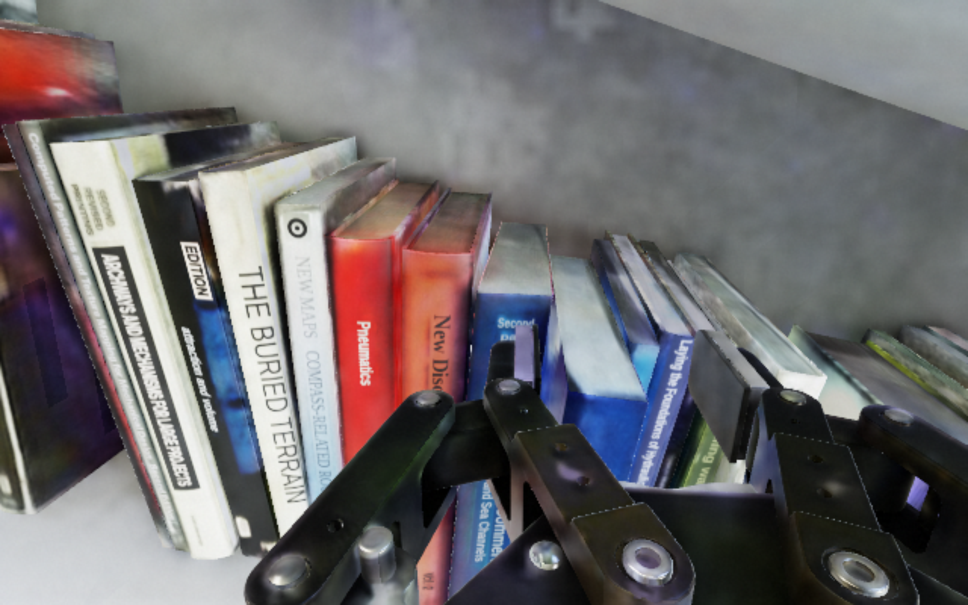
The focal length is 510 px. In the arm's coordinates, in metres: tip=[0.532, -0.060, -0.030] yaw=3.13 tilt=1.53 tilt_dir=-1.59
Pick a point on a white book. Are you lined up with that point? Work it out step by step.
White book: pixel (796, 374)
Where the gripper would land if lowered vertically: (596, 380)
Gap right in the image ≈ 0.085 m
Gap up in the image ≈ 0.034 m
Image right, in the arm's axes = (cos(yaw), sin(yaw)) = (cos(3.13), sin(3.13)) = (-1.000, 0.012)
Image up, in the arm's axes = (-sin(yaw), cos(yaw)) = (-0.012, -1.000)
Move = gap right * image right + gap up * image up = 0.085 * (-1.000, 0.012) + 0.034 * (-0.012, -1.000) = (-0.085, -0.033) m
New position = tip + move = (0.532, -0.060) + (-0.085, -0.033) = (0.447, -0.093) m
Length of the move = sqrt((-0.085)^2 + (-0.033)^2) = 0.091 m
Lined up (within 0.02 m)? 0.091 >= 0.02, so no
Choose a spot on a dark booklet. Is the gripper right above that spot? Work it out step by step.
Dark booklet: pixel (180, 120)
Where the gripper would land if lowered vertically: (596, 380)
Gap right in the image ≈ -0.236 m
Gap up in the image ≈ 0.153 m
Image right, in the arm's axes = (cos(yaw), sin(yaw)) = (cos(3.13), sin(3.13)) = (-1.000, 0.012)
Image up, in the arm's axes = (-sin(yaw), cos(yaw)) = (-0.012, -1.000)
Move = gap right * image right + gap up * image up = -0.236 * (-1.000, 0.012) + 0.153 * (-0.012, -1.000) = (0.234, -0.156) m
New position = tip + move = (0.532, -0.060) + (0.234, -0.156) = (0.766, -0.216) m
Length of the move = sqrt(0.234^2 + (-0.156)^2) = 0.281 m
Lined up (within 0.02 m)? 0.281 >= 0.02, so no
